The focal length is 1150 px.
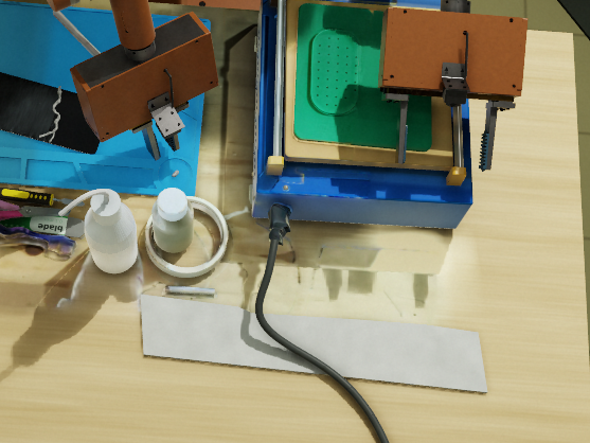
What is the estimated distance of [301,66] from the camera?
1384mm

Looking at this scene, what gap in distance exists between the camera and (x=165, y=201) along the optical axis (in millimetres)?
1317

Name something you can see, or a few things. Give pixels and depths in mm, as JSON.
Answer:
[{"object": "cream tape roll", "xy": [215, 213], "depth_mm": 1419}, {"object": "black power cord", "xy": [341, 378], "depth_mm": 1365}, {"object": "light grey flat strip", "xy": [340, 348], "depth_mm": 1388}]

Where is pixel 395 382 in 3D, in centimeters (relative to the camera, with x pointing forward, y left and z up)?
(137.9, -12.1, -19.3)

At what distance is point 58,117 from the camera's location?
4.786ft

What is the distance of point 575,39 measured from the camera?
2448 mm

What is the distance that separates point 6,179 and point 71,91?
14.5cm

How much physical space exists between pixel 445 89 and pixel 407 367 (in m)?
0.349

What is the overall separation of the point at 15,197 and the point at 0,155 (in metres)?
0.063

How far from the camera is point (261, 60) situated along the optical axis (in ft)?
4.644

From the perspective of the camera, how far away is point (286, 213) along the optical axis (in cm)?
137.1

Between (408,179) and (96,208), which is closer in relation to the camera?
(96,208)

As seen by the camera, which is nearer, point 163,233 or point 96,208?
point 96,208

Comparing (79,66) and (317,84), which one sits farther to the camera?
(317,84)

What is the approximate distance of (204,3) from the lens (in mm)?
2098

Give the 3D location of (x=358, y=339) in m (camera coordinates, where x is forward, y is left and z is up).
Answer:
(1.394, -0.077, -0.143)

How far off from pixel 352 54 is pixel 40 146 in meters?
0.408

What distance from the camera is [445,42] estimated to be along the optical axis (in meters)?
1.280
